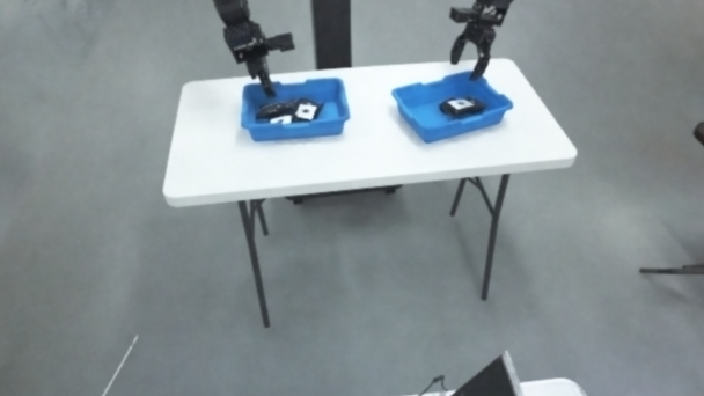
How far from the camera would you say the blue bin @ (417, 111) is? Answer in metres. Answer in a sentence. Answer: Measured from the camera, the blue bin @ (417, 111) is 1.63 m away.
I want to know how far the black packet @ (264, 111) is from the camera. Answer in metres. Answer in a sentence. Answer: The z-distance from the camera to the black packet @ (264, 111) is 1.60 m.
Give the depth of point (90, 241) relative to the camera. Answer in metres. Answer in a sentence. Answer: The distance between the lens and point (90, 241) is 2.26 m.
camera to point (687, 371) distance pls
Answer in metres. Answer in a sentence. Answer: The distance from the camera to point (687, 371) is 1.77 m.
